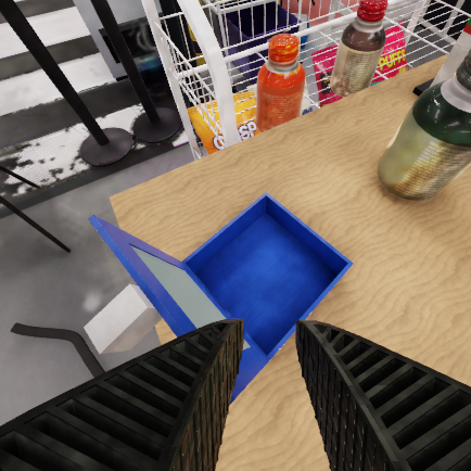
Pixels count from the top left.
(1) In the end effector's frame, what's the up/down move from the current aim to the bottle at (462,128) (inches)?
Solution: 2.8 up
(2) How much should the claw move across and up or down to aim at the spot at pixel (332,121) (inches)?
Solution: 3.4 right, 3.8 up
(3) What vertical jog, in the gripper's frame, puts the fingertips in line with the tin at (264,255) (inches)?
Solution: 1.4 down
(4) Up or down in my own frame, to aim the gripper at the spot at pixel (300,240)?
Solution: down
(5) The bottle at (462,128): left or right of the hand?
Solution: right
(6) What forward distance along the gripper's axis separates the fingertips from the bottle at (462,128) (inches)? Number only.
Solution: 5.2
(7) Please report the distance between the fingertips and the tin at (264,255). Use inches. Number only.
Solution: 6.4
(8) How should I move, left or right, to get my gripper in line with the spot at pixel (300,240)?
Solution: right
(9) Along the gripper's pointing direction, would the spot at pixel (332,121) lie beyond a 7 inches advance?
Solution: Yes.
